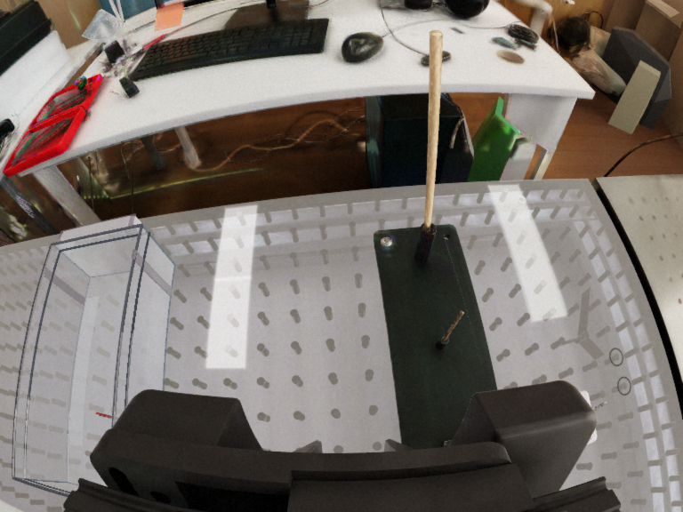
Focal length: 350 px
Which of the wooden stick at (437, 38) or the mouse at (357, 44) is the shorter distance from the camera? The wooden stick.
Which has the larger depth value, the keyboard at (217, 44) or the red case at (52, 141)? The keyboard.
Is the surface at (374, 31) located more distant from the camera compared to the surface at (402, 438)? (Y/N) Y.
